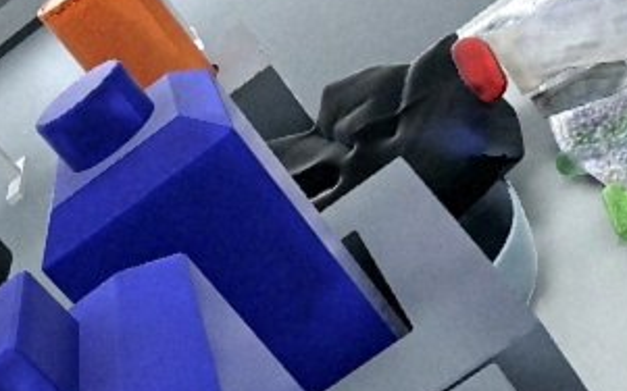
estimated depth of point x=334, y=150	348mm
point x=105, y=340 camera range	103mm
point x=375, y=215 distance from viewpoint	232mm
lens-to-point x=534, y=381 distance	173mm
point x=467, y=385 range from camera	166mm
